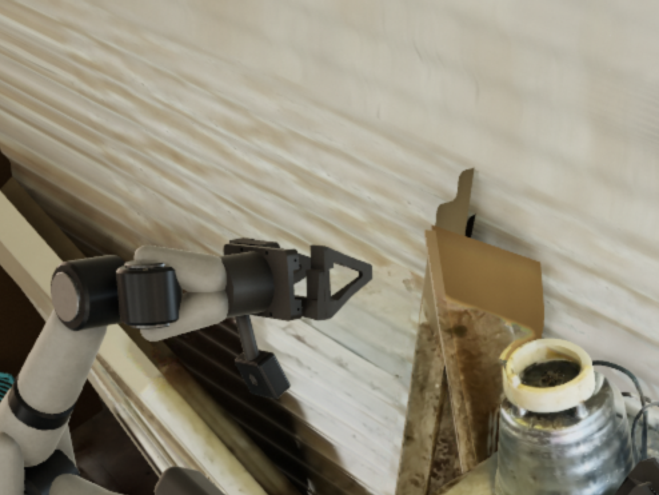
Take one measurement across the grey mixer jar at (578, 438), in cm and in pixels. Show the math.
Physical span ≈ 15.8 cm
Endpoints: (499, 433), (632, 442)
Span in pixels = √((632 - 499)² + (442 - 433)²) = 133 px
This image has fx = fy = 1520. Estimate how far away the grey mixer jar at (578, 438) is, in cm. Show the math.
Depth = focal length · physical span / span in pixels = 1520 · 15.8 / 133 = 180.6 cm
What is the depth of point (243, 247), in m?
1.42
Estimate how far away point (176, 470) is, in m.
1.22
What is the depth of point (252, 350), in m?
1.42
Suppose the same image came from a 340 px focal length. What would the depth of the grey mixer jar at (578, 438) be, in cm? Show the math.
Depth = focal length · physical span / span in pixels = 340 · 15.8 / 133 = 40.4 cm
